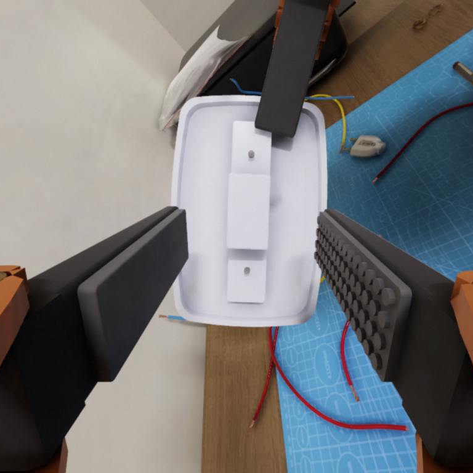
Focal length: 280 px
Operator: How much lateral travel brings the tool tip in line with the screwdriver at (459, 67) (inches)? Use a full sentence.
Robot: To line the gripper up with the screwdriver, it needs to move 10.7 inches right.
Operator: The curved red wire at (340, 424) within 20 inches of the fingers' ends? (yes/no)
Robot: Yes.
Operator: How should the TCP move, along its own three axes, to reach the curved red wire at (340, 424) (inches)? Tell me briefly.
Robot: You'd move 3.2 inches right, 8.4 inches down and 3.3 inches forward.
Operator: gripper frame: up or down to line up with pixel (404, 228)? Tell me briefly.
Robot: Go down.
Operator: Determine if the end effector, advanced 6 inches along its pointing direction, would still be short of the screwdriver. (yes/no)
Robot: Yes.
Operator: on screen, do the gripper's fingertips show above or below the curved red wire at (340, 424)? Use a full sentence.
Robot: In the camera image, the gripper's fingertips are above the curved red wire at (340, 424).
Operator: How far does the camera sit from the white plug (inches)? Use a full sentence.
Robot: From where the picture was taken, the white plug is about 15.7 inches away.
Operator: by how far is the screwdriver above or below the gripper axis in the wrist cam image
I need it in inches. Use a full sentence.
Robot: The vertical component of the screwdriver's offset from the gripper axis, in the wrist image, is 5.3 inches up.
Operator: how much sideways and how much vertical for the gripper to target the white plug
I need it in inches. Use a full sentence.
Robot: Depth aside, aligning with the white plug needs a move of 6.3 inches right and 1.4 inches up.
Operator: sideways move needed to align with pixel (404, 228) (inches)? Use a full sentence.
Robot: The left/right gap between the gripper fingers and pixel (404, 228) measures 6.8 inches right.
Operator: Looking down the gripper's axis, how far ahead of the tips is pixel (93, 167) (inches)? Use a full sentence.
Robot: Measured along the approach axis, the fingertips are short of pixel (93, 167) by 13.2 inches.
